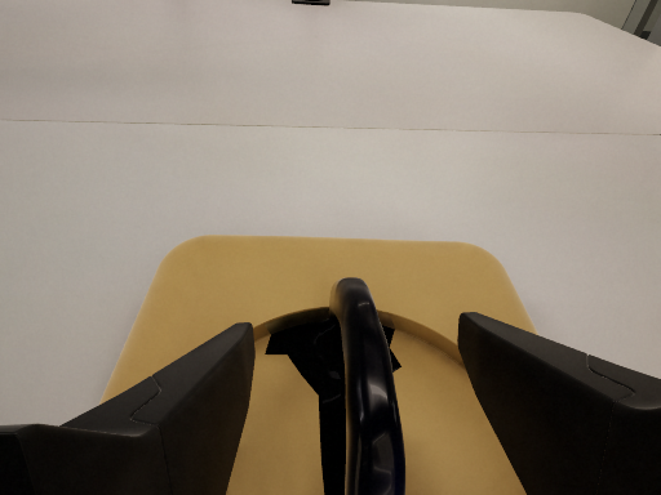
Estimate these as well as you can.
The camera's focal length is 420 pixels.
1. Give the two-axis move, ignoring depth, that centers the gripper on the spot at (417, 157). Measure in inches. Reply in plain English.
That's 3.0 inches to the right and 1.0 inches up.
2. Lateral offset, tool tip to the spot at (195, 84)? Measure in inches. Reply in plain English.
Around 5.5 inches to the left.
3. is the gripper right of the spot at (541, 271)
Answer yes or no.
No.
4. In gripper-forward terms, how far away is the spot at (417, 157) from the tips? Measure in inches. Reply in plain English.
Approx. 10.3 inches.
5. If the end effector travels 20 inches straight along where it's pointed, does it stop short of the spot at (195, 84)? Answer yes or no.
No.
6. how far do the fingers have to go forward to get to the spot at (541, 271)
Measure in inches. Reply in plain English.
5.4 inches or so.
